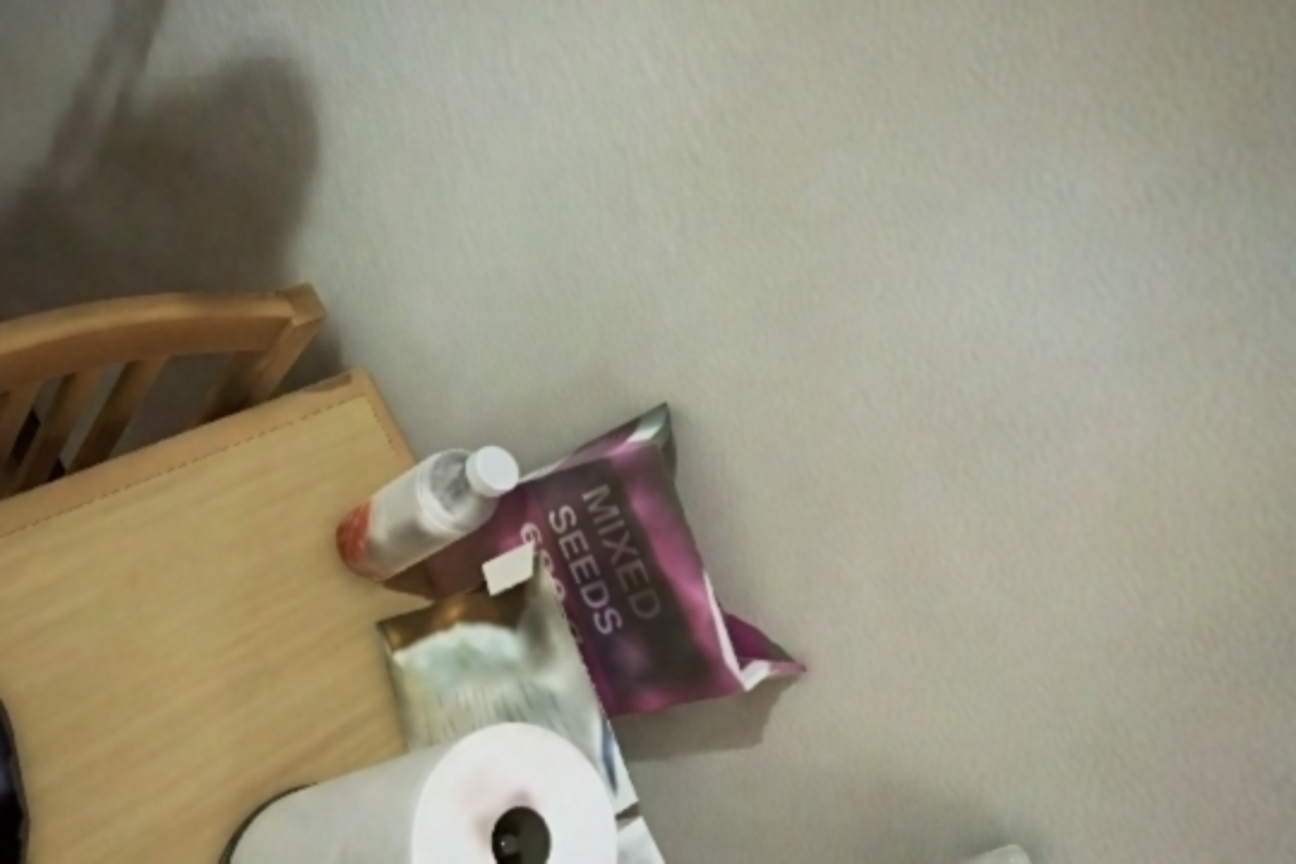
| the plastic bottle @ (375, 531) breadth | 7cm |
| distance camera to the plastic bottle @ (375, 531) | 102cm |
